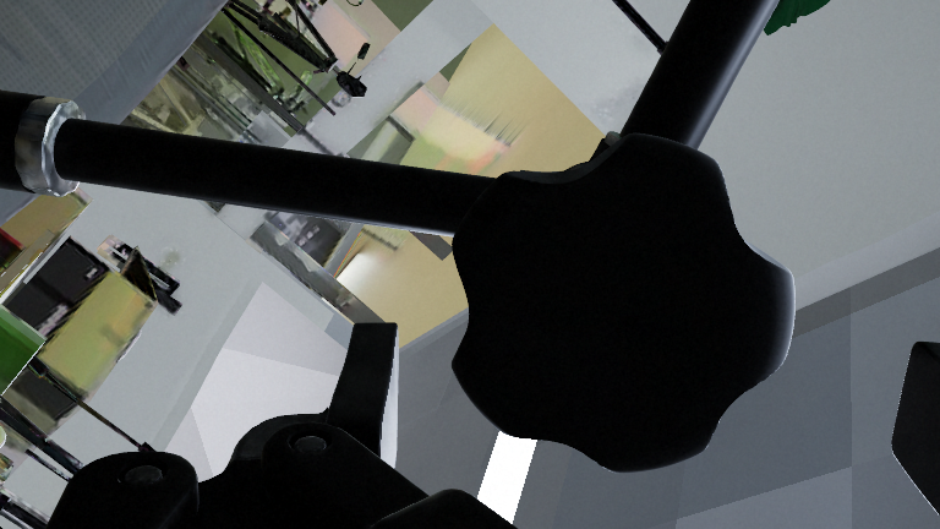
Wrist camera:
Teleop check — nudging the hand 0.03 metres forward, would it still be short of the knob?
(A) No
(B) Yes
A
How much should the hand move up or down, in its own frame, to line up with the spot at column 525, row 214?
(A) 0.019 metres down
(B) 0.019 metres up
B
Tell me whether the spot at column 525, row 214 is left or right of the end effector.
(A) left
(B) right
A
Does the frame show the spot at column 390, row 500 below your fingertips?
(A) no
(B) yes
B
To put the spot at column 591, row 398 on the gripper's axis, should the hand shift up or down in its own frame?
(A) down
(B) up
A
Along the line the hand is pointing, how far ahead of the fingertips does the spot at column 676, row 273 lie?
0.017 metres.
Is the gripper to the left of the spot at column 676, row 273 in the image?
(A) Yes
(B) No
A
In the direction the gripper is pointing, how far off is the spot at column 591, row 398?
0.016 metres.
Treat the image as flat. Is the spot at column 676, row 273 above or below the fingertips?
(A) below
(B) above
B
